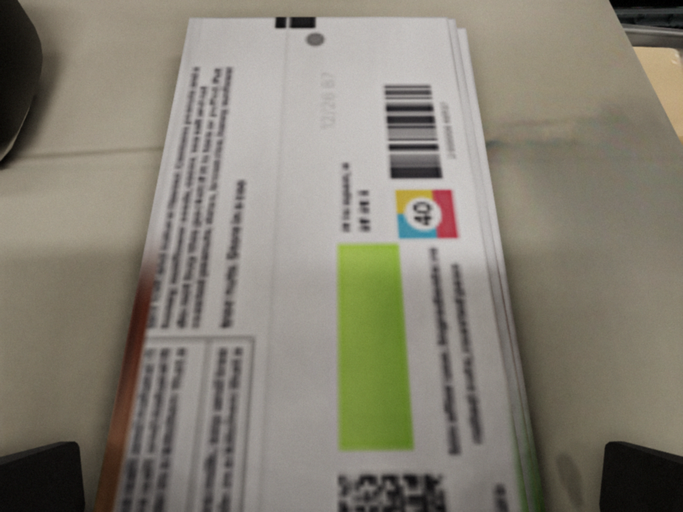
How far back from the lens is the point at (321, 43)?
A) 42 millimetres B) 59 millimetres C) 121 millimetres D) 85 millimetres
C

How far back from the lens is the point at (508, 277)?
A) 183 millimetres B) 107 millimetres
B

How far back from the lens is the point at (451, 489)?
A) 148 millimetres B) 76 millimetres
B

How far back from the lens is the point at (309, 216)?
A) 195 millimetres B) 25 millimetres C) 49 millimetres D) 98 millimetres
D

